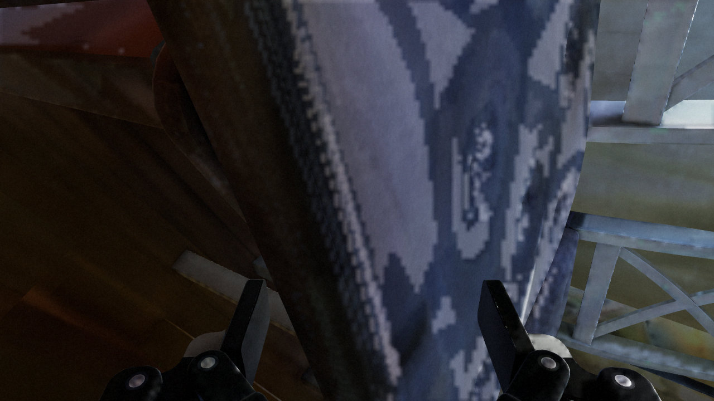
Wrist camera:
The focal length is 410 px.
From the camera, how far is the spot at pixel (x=558, y=215) in centimetres? Answer in JSON.
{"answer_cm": 42.4}

I need to know which is nearer the camera, the spot at pixel (x=79, y=167) or the white chair at (x=647, y=356). Answer in JSON.
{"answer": "spot at pixel (x=79, y=167)"}

what depth is the spot at pixel (x=468, y=205) at
[centimetres] Answer in JSON.
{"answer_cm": 18.7}

Where along the depth axis is the spot at pixel (x=515, y=241), counting from the camera in centimetres? Answer in JSON.
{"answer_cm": 28.8}

How far into the scene is the spot at pixel (x=240, y=333), counting from the camera in centimetres? Answer in JSON.
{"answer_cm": 13.5}

What's the camera's distance to the spot at pixel (x=413, y=172) in centimetres? Answer in JSON.
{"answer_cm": 12.9}

how far away is the white chair at (x=647, y=356) from the spot at pixel (x=468, y=205)
[centimetres] Answer in JSON.
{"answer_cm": 97.9}

